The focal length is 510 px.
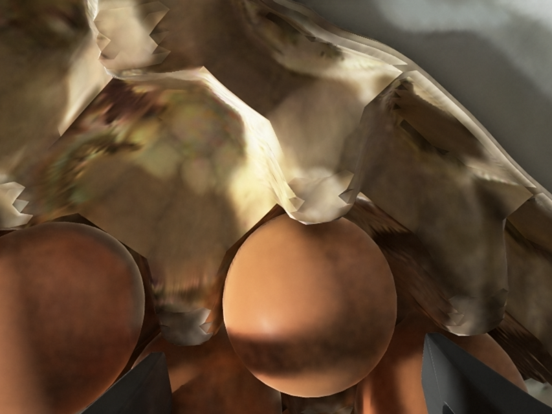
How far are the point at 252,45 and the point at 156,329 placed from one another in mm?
79

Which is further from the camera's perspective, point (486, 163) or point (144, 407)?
point (486, 163)

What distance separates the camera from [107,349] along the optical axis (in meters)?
0.11

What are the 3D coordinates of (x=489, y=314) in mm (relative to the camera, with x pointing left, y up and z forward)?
(-49, -25, 118)

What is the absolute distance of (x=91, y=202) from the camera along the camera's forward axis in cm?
12.6

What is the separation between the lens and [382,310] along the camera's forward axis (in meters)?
0.11

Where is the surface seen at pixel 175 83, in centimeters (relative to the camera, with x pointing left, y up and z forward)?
(2.5, 3.0, 12.5)

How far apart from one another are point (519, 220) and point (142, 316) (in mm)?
113

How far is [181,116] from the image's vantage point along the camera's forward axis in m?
0.15

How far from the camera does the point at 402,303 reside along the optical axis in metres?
0.14

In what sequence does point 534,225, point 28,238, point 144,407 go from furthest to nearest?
point 534,225, point 28,238, point 144,407

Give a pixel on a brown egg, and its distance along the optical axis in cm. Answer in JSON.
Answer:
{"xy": [324, 292], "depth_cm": 10.2}

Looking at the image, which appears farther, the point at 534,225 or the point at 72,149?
the point at 534,225

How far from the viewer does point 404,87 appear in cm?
12.2

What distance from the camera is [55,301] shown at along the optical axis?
0.348 ft

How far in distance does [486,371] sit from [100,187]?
0.10m

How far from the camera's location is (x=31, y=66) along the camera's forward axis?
13.1 cm

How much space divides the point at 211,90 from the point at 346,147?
0.04m
